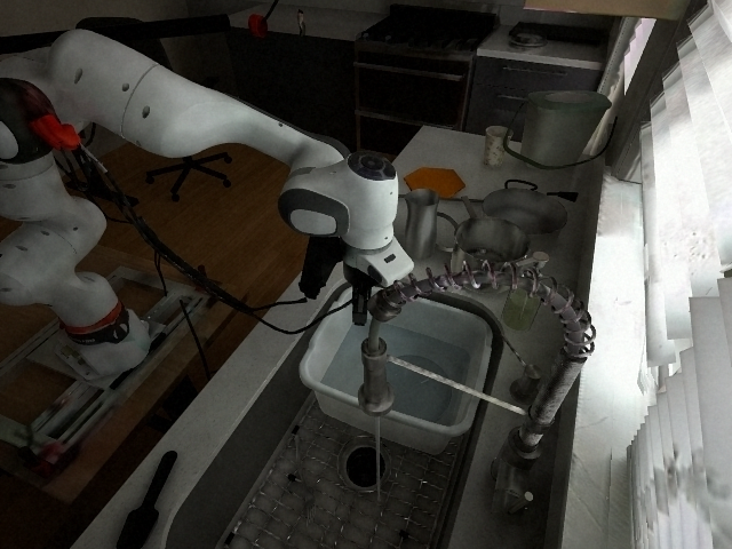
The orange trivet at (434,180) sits 131.5 centimetres from the camera.
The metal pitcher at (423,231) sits 98.6 centimetres from the camera.
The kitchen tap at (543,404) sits 49.6 centimetres from the camera.
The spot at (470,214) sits 102.1 centimetres from the camera.
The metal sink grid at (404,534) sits 79.1 centimetres from the camera.
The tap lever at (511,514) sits 55.8 centimetres from the camera.
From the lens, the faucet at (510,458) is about 59.2 centimetres away.
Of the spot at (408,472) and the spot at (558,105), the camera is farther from the spot at (558,105).
